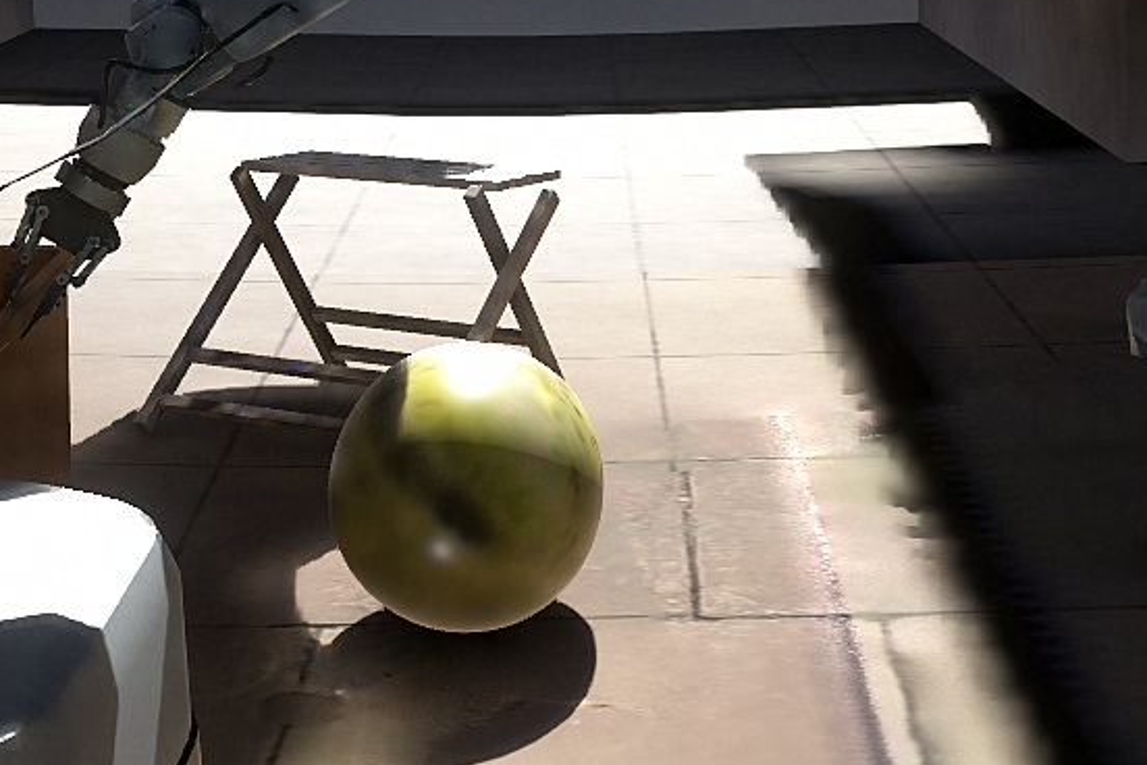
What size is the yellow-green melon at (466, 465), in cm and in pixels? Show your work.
True size ~ 25.3 cm
Edge pixels: (466, 343), (466, 631)
Apparent size = 631 - 343 = 288 px
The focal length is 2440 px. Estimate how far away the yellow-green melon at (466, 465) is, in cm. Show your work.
Distance from the camera = focal length * true size / apparent size = 2440 * 25.3 / 288 = 214.3 cm
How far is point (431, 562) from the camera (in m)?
2.03
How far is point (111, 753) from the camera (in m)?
1.45
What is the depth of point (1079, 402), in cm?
285.9
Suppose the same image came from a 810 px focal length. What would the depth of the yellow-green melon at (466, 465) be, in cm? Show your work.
Distance from the camera = focal length * true size / apparent size = 810 * 25.3 / 288 = 71.2 cm
